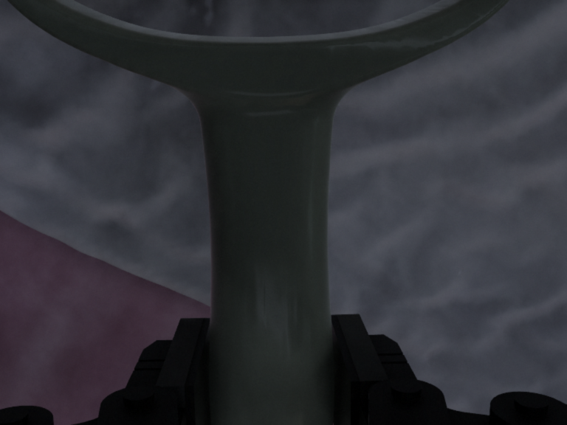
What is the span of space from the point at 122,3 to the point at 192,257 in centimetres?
8.0

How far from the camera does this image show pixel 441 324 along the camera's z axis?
22.6 centimetres

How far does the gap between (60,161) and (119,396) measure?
0.387 ft

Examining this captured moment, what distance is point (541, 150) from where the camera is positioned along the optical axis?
0.698ft

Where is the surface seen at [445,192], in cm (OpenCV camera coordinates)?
(5.2, -0.6, 21.8)

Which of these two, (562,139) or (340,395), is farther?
(562,139)

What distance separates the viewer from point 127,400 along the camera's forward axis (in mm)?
106

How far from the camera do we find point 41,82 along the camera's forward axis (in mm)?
204

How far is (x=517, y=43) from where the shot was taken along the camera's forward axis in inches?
8.05

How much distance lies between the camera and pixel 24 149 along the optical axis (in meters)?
0.207

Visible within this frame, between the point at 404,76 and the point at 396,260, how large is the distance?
59 millimetres

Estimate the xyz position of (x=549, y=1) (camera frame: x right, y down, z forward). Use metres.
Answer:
(0.078, -0.062, 0.200)

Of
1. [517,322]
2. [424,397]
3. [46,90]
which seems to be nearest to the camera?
[424,397]

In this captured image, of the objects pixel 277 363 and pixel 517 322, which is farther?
pixel 517 322

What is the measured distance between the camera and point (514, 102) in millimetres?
209

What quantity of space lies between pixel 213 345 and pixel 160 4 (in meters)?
0.113

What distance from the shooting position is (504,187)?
0.216m
